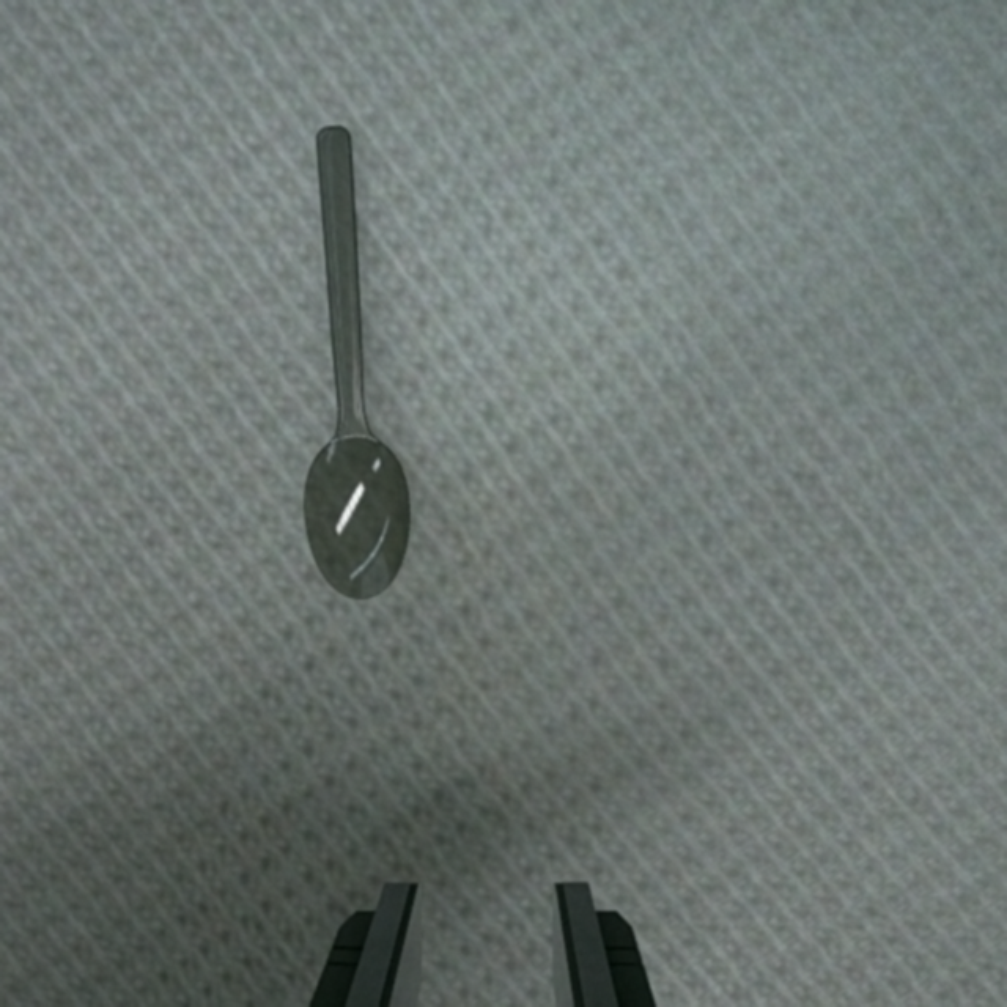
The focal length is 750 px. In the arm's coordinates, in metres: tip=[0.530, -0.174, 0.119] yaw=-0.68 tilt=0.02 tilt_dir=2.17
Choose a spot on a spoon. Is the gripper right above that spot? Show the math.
Spoon: pixel (372, 477)
Going straight down, the gripper lands at: (498, 769)
Gap right in the picture ≈ -0.037 m
Gap up in the picture ≈ 0.087 m
Picture right, in the arm's axes = (cos(yaw), sin(yaw)) = (cos(-0.68), sin(-0.68)) = (0.778, -0.629)
Picture up, in the arm's axes = (-sin(yaw), cos(yaw)) = (0.629, 0.778)
Move = gap right × picture right + gap up × picture up = -0.037 × (0.778, -0.629) + 0.087 × (0.629, 0.778) = (0.026, 0.091) m
Goal = tip + move = (0.530, -0.174) + (0.026, 0.091) = (0.556, -0.083) m
Length of the move = √(0.026² + 0.091²) = 0.095 m
Lined up (within 0.02 m)? 0.095 ≥ 0.02, so no
